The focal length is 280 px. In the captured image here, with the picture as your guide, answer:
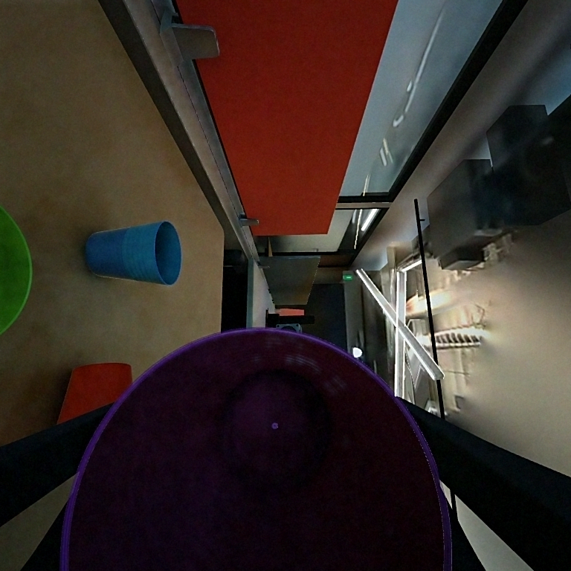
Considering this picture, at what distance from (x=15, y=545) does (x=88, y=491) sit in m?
0.295

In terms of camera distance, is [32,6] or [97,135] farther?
[97,135]

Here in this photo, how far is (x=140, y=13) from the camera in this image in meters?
0.366

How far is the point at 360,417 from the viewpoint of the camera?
9.2cm

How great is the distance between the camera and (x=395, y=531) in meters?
0.071

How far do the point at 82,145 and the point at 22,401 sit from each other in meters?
0.261

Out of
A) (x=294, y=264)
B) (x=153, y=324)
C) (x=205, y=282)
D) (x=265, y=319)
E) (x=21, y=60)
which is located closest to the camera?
(x=21, y=60)

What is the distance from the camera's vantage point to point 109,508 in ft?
0.220

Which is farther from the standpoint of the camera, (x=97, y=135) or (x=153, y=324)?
(x=153, y=324)

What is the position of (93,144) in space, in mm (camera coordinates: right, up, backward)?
(-222, 163, -327)

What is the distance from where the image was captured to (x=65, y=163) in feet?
0.936

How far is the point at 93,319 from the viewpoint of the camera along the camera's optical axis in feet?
1.061

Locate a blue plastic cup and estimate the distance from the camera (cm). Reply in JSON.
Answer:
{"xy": [131, 245], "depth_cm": 30.1}

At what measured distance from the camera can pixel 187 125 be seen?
54.2 centimetres

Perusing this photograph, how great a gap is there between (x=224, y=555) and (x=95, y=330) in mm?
313

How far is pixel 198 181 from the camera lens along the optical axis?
72.7 cm

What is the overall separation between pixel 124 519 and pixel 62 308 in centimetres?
27.8

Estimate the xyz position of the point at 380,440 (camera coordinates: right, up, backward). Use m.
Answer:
(0.027, -0.045, -0.082)
